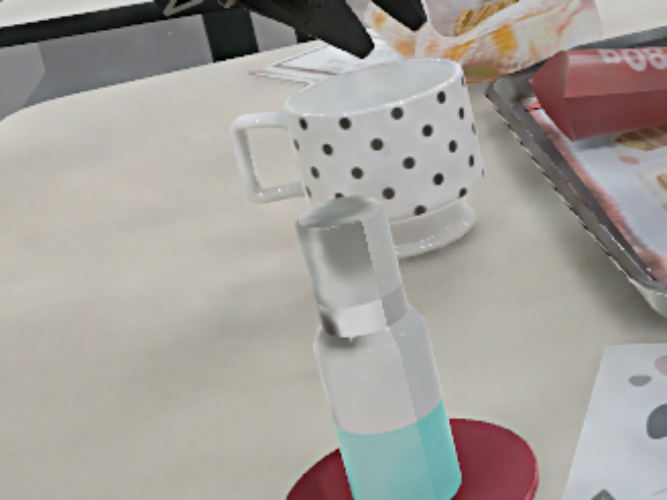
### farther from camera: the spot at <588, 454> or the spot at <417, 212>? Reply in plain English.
The spot at <417, 212> is deeper.

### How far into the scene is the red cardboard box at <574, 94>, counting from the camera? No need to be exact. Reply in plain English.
About 0.69 m from the camera.

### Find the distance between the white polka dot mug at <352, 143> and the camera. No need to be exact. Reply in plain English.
It's 0.61 m away.

